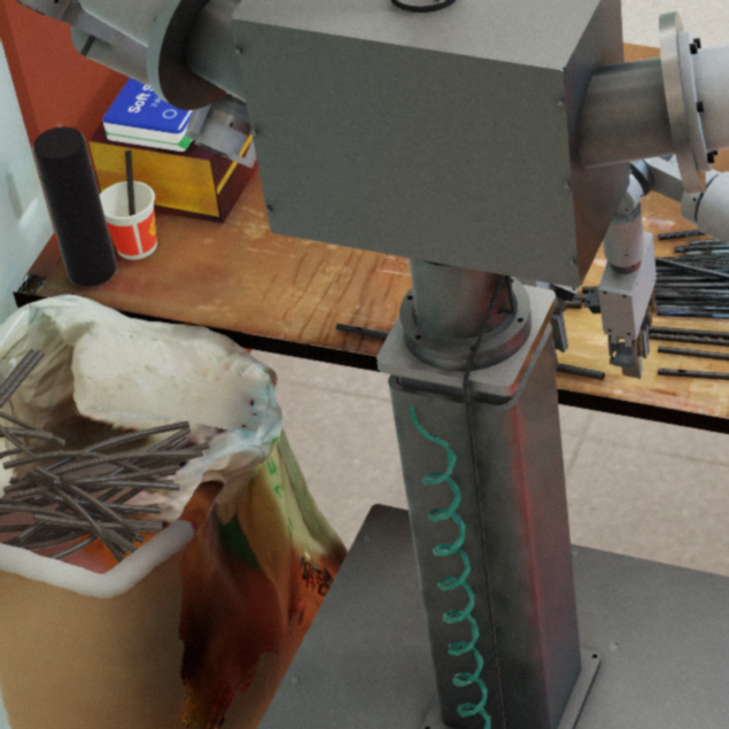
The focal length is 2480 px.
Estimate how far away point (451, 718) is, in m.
2.950
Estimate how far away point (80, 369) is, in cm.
322.3
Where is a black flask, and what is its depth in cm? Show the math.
Position in the image: (91, 258)
Endpoints: (56, 234), (106, 221)
Span in the image = sqrt((106 - 56)^2 + (234 - 221)^2) = 52 px
Real span ≈ 6.6 cm
Depth = focal length * real span / span in the image = 2480 * 6.6 / 52 = 314.8 cm
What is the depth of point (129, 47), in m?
2.578
